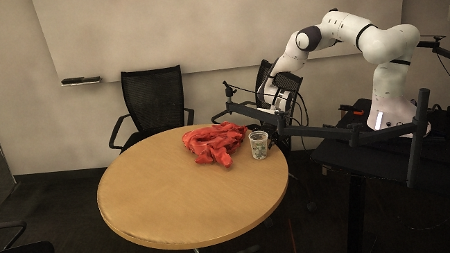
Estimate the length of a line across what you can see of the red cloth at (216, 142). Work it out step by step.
Physical span ≈ 30.2 cm
Opposite edges: (182, 137), (239, 146)
Span in pixels = √((239 - 182)² + (146 - 137)²) = 58 px
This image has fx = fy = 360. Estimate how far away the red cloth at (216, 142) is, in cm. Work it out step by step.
Distance = focal length × physical span / span in pixels = 360 × 30.2 / 58 = 187.4 cm
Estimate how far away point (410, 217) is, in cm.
219.7
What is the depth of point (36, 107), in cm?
284.1
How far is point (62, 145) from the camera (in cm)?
298.3
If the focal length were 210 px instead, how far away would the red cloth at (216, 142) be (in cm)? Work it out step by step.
Distance = focal length × physical span / span in pixels = 210 × 30.2 / 58 = 109.3 cm
